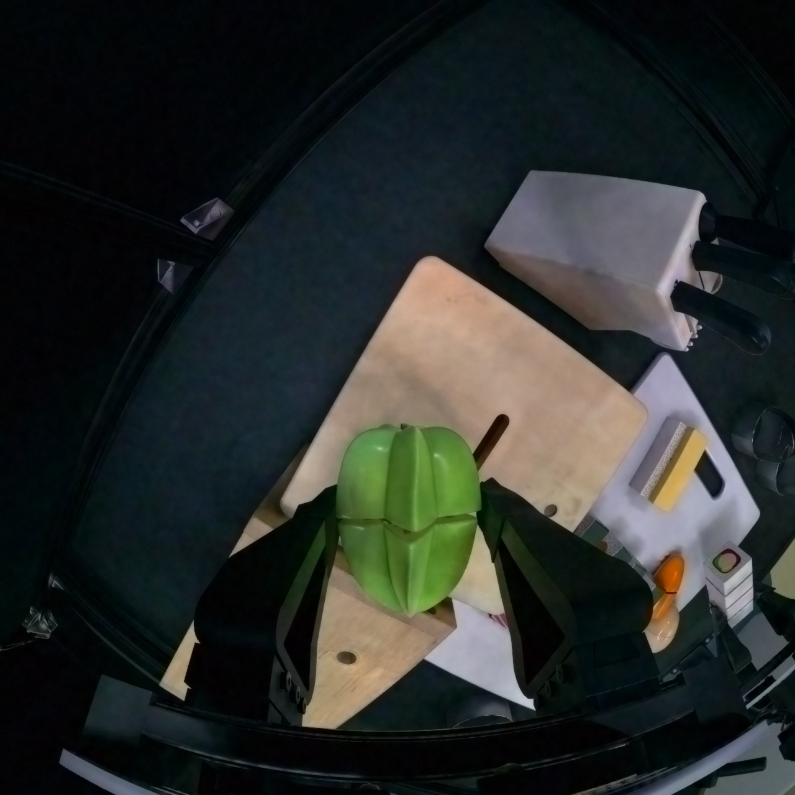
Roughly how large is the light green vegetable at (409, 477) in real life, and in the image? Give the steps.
Real span ≈ 4.8 cm
Opposite edges: (339, 471), (479, 483)
Span in the image = √((479 − 339)² + (483 − 471)²) = 141 px
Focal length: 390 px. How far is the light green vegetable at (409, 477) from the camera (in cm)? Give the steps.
Distance = focal length × real span ÷ span in the image = 390 × 4.8 ÷ 141 = 13.3 cm
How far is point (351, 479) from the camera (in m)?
0.13
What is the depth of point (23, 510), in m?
0.23
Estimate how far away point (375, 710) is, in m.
0.37
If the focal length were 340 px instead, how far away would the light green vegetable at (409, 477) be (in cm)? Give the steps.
Distance = focal length × real span ÷ span in the image = 340 × 4.8 ÷ 141 = 11.6 cm
